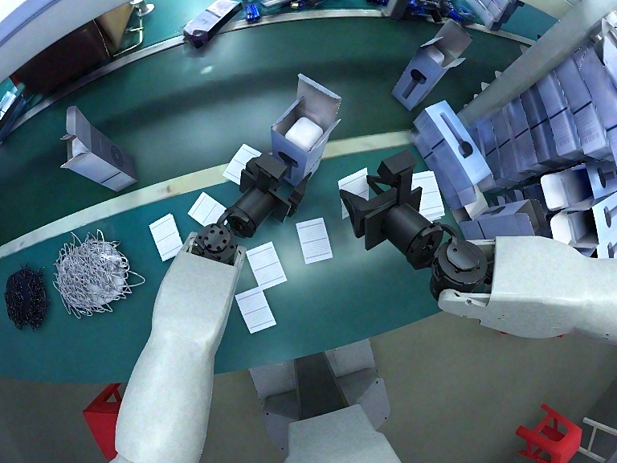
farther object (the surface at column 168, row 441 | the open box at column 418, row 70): the open box at column 418, row 70
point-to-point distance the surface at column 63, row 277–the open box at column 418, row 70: 949 millimetres
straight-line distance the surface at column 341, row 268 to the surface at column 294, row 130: 293 millimetres
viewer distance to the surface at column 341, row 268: 553 millimetres
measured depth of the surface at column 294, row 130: 383 millimetres
